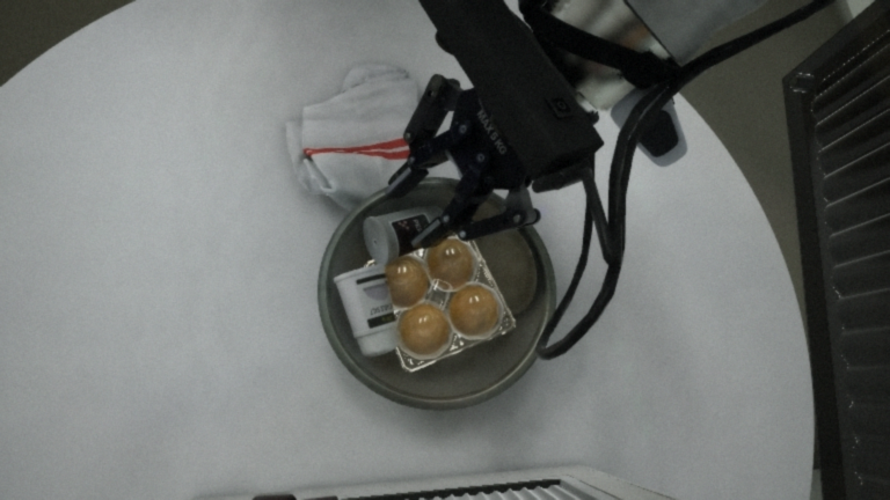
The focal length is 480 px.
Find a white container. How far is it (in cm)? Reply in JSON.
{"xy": [369, 303], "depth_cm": 38.4}
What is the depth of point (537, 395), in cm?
46.0
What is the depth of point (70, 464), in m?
0.408
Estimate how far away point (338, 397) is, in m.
0.443
